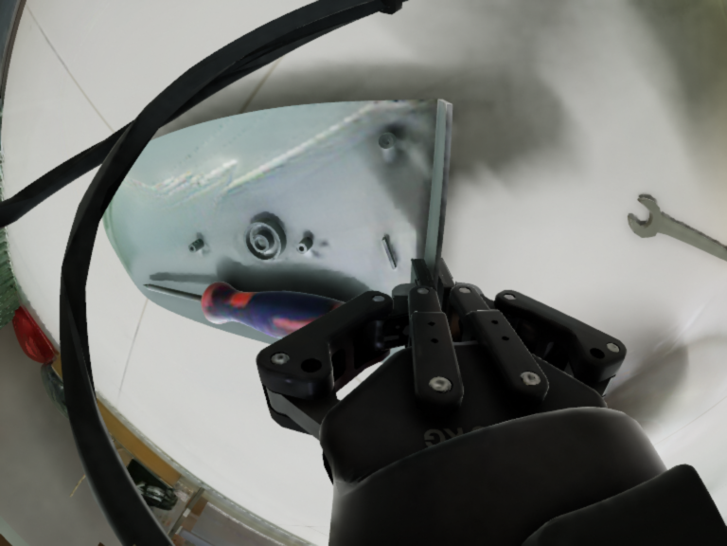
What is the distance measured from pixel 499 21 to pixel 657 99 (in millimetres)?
122

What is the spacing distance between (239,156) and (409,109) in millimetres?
109

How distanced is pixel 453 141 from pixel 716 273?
273mm

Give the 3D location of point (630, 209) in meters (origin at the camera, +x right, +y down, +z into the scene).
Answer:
(0.190, -0.045, 0.165)

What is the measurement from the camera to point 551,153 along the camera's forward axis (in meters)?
0.168

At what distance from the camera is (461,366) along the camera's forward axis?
0.088m

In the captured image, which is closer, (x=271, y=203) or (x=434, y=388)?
(x=434, y=388)

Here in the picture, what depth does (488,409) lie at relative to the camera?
7.1 cm

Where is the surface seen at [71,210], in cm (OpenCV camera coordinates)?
(-43.1, -9.1, 31.8)

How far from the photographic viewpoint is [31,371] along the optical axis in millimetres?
708

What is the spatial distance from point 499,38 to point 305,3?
0.129 meters

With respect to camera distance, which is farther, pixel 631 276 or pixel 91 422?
pixel 631 276

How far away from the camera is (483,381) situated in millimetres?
81

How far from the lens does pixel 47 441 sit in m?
0.624

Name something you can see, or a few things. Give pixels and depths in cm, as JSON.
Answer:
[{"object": "grey combination wrench", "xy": [653, 224], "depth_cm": 15.8}]

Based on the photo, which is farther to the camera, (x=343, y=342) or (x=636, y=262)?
(x=636, y=262)

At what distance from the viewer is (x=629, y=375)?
224mm

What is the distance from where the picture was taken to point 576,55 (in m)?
0.133
